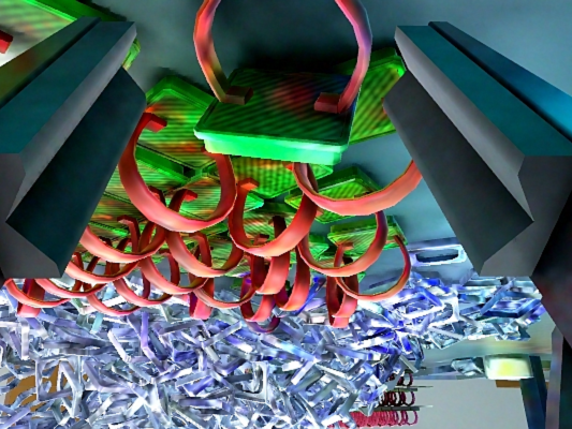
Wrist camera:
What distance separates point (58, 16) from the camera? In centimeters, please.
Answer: ~12.6 cm
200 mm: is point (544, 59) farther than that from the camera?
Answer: no
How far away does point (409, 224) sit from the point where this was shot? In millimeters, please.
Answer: ~303 mm
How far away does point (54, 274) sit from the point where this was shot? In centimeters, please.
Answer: ~6.2 cm
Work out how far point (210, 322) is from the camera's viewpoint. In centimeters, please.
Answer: ~41.8 cm
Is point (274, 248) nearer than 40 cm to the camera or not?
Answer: yes
